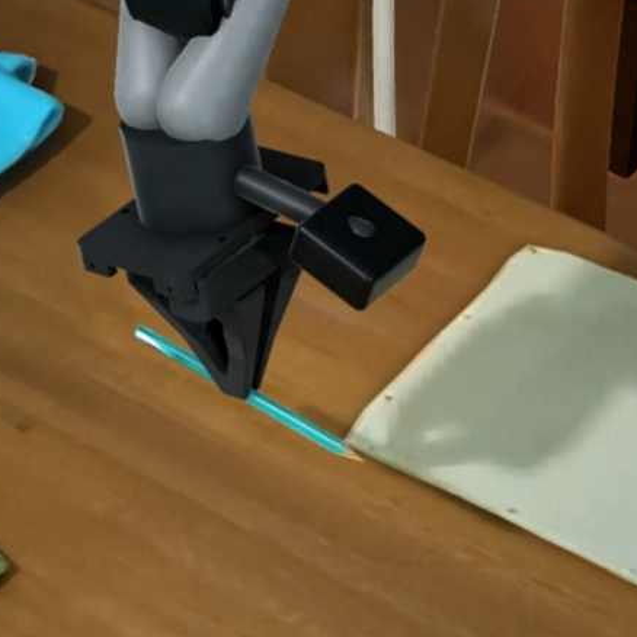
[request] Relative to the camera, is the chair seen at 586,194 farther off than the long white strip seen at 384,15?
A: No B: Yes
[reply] A
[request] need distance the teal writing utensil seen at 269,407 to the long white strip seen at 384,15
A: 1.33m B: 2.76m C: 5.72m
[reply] A
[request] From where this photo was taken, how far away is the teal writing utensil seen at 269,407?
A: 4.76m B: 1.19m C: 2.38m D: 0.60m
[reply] B
